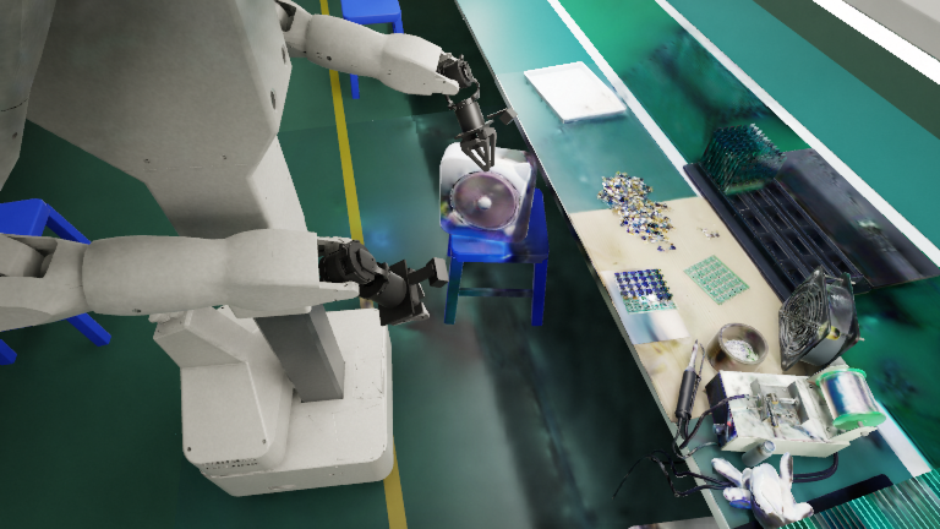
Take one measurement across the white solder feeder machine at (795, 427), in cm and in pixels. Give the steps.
Real size ≈ 13.6 cm
Edges: (794, 376), (797, 455)
Size in the image = √((797 - 794)² + (455 - 376)²) = 79 px
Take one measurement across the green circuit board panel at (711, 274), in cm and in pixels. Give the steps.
Real size ≈ 11.1 cm
Edges: (698, 262), (735, 297)
Size in the image = √((735 - 698)² + (297 - 262)²) = 51 px
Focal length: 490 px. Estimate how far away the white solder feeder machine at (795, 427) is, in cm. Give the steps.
Distance from the camera = focal length · real size / size in the image = 490 · 13.6 / 79 = 84.4 cm
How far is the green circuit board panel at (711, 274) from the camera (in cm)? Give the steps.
Distance from the camera = focal length · real size / size in the image = 490 · 11.1 / 51 = 106.6 cm
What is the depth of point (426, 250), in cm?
212.6
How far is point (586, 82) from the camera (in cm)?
162.2
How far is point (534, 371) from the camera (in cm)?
178.0
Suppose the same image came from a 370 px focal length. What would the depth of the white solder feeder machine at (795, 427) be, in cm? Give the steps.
Distance from the camera = focal length · real size / size in the image = 370 · 13.6 / 79 = 63.7 cm
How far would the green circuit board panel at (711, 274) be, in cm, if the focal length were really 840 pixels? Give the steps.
Distance from the camera = focal length · real size / size in the image = 840 · 11.1 / 51 = 182.8 cm
